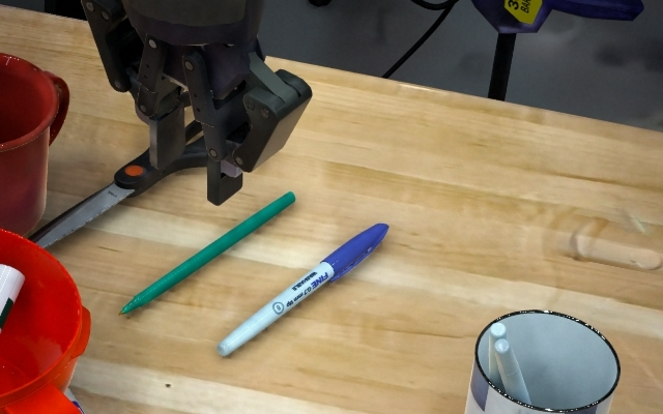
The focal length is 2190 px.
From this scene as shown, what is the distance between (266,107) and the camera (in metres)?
1.07

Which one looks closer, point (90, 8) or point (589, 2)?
point (90, 8)

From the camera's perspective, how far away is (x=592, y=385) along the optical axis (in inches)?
44.54

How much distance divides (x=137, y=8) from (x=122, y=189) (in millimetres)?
258

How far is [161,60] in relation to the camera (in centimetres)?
110.8

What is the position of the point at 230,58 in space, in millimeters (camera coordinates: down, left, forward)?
(-73, 50, 1076)

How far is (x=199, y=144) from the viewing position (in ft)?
4.38

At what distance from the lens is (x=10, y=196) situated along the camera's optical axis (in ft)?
4.08

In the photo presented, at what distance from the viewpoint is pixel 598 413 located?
42.63 inches

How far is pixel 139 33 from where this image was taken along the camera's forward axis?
1.12 m

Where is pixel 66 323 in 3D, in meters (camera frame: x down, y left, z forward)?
(0.061, 0.138, 1.143)

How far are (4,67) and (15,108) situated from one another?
2.7 cm

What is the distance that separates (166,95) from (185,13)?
11.3cm

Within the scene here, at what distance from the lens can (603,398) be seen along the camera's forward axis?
1.08 meters

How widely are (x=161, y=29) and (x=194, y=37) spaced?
0.02m

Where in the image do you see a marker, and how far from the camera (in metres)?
(288, 297), 1.238 metres

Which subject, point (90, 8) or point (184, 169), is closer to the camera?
point (90, 8)

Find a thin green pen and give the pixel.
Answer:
[204, 257]

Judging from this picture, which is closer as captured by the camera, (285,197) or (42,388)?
(42,388)
